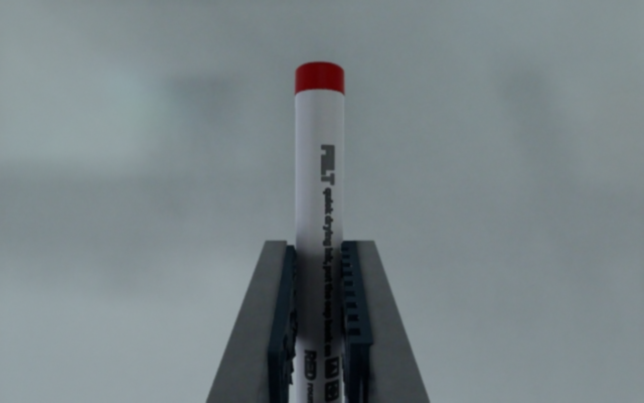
Point (543, 134) is at a depth of 17.0 centimeters.
The distance separating point (543, 134) and point (266, 156) is roughly 12.1 centimeters.
In camera coordinates, point (360, 180) has a depth of 19.2 centimeters.
Between point (200, 119) and point (18, 281), the object deeper in the scene is point (18, 281).
The camera is separated from point (394, 325) by 7.4 centimeters.
In camera coordinates, point (139, 377) has a depth of 28.0 centimeters.
